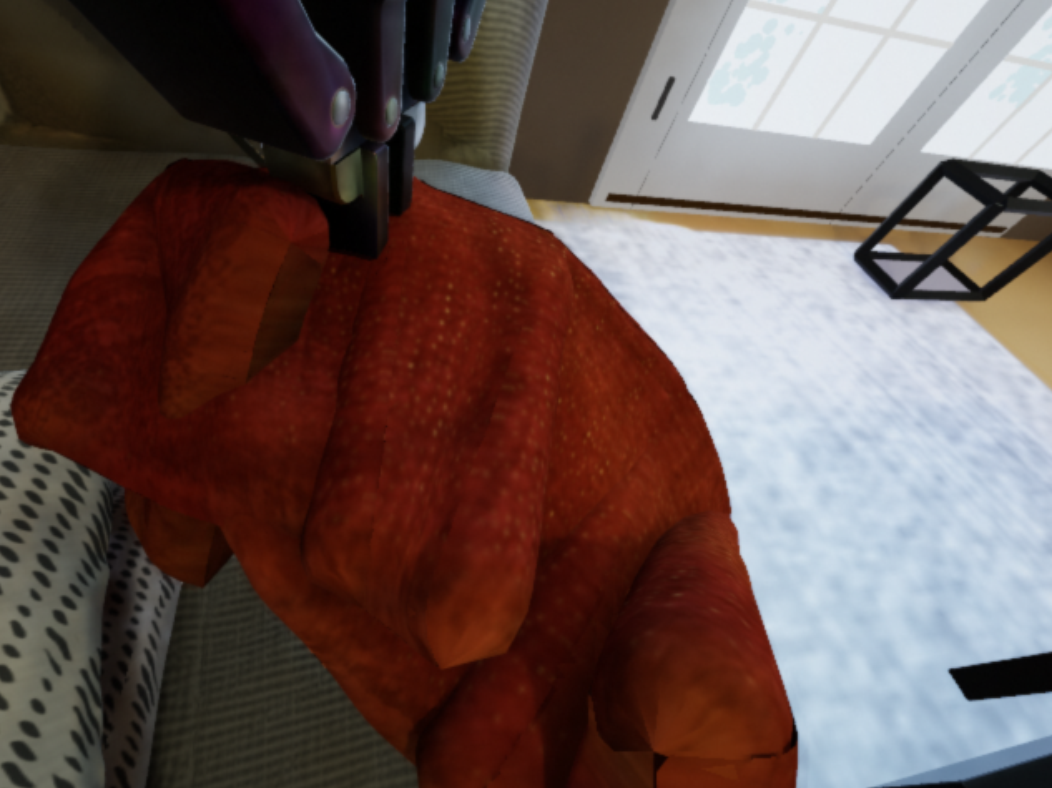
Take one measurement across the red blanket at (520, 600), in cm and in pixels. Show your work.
Physical size ≈ 12.4 cm
Endpoints: (367, 725), (717, 442)
Size in pixels = √((717 - 367)² + (725 - 442)²) = 450 px
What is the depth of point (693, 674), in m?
0.069
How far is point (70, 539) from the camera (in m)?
0.188
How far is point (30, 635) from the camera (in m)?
0.161
